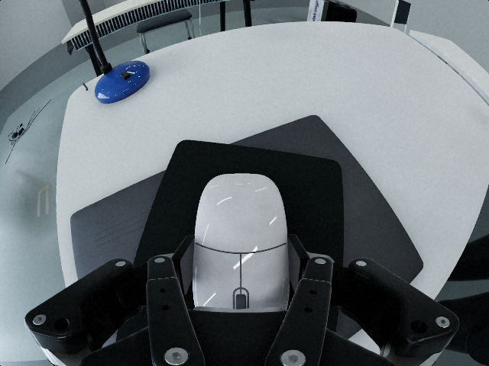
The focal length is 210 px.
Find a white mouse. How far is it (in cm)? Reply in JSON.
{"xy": [229, 232], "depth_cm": 11.9}
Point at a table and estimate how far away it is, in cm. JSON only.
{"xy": [432, 44], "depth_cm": 59.6}
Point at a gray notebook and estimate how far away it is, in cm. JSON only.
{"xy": [364, 217], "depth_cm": 16.6}
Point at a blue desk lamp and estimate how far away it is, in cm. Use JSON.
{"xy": [118, 78], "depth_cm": 26.5}
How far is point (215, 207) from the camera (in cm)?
13.0
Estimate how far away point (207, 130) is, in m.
0.24
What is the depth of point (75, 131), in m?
0.25
